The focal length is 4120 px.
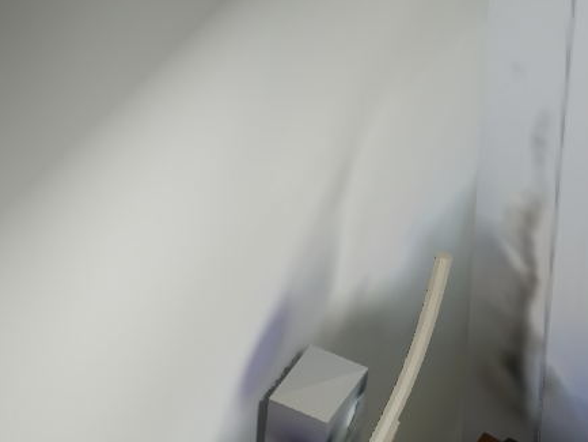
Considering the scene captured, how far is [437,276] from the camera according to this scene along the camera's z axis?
1.855 m

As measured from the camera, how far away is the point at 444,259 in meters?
1.851

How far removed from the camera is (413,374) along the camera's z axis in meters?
1.868

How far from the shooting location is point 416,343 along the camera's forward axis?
6.123 ft

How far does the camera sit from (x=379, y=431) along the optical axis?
6.117ft

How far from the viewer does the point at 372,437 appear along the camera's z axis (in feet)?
6.119

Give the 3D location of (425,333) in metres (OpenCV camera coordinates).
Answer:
(0.060, 0.051, 1.865)

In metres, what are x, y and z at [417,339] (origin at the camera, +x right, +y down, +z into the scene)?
(0.056, 0.054, 1.866)

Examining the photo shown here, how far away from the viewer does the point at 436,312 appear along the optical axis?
186.3cm

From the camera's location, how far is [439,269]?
72.96 inches

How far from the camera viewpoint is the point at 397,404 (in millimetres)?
1867

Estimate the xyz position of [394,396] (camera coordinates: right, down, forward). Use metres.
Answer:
(0.046, 0.079, 1.868)
